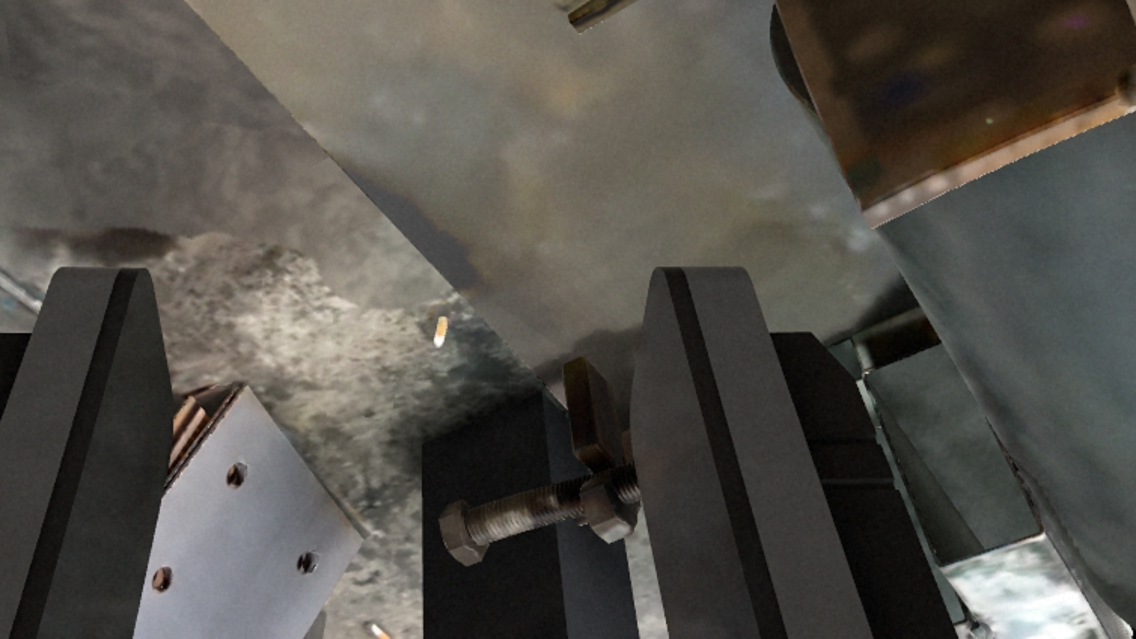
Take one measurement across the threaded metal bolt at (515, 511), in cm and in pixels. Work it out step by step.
Actual size: about 6.3 cm
Endpoints: (443, 540), (581, 485)
Size in pixels = sqrt((581 - 443)^2 + (540 - 485)^2) = 149 px
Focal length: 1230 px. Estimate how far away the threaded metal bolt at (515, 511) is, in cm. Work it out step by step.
Depth = focal length * actual size / size in pixels = 1230 * 6.3 / 149 = 52.0 cm
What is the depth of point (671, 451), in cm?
9.5
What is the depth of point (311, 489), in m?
1.259
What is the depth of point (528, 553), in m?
1.055
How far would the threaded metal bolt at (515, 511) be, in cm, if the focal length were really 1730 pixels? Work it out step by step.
Depth = focal length * actual size / size in pixels = 1730 * 6.3 / 149 = 73.1 cm
